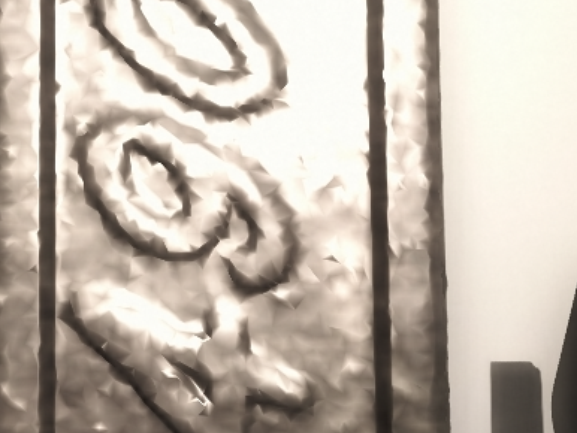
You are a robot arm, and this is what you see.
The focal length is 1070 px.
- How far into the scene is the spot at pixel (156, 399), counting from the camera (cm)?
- Its depth is about 11.3 cm.
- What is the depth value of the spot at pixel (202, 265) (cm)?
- I'd estimate 11.5 cm.
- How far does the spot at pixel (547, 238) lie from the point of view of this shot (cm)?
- I'd say 14.6 cm.
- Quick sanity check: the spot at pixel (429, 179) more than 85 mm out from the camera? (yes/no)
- Yes
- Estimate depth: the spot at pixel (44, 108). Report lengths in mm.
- The spot at pixel (44, 108) sits about 115 mm away.
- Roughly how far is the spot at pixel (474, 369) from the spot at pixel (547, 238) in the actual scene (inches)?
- Roughly 0.8 in.
